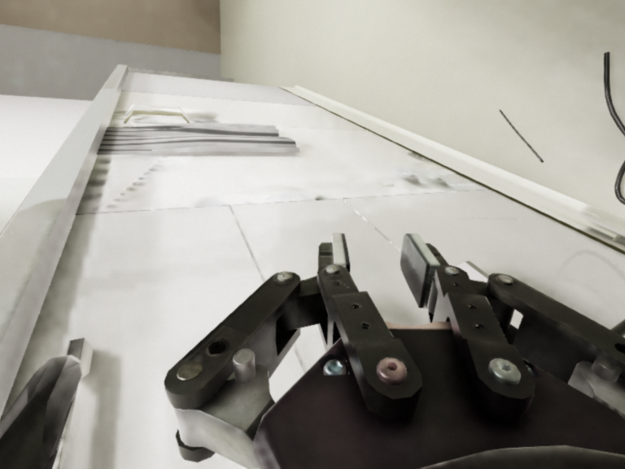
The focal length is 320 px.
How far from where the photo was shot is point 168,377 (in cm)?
7.8

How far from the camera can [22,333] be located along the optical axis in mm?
247

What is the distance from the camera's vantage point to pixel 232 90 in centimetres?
153.8

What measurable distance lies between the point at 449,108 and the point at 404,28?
36.3cm

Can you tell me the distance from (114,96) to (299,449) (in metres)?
1.142

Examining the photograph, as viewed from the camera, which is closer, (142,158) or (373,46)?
(142,158)

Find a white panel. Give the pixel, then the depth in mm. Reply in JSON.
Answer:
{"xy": [250, 179], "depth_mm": 587}

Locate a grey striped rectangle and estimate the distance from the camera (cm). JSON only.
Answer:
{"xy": [224, 136], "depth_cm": 75.6}

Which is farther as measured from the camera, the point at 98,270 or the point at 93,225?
the point at 93,225

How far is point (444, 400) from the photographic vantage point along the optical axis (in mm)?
72

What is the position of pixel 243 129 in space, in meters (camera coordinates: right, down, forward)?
(-0.176, -0.275, 0.845)

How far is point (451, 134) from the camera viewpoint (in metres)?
0.929

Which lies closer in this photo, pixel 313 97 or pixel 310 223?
pixel 310 223

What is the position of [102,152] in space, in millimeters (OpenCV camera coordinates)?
(-382, -150, 608)

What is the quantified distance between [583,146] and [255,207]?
2.195ft

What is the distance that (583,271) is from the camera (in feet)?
1.432

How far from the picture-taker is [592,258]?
0.475 metres

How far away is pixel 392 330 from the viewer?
0.308ft

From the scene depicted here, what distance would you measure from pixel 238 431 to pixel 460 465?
0.050 metres
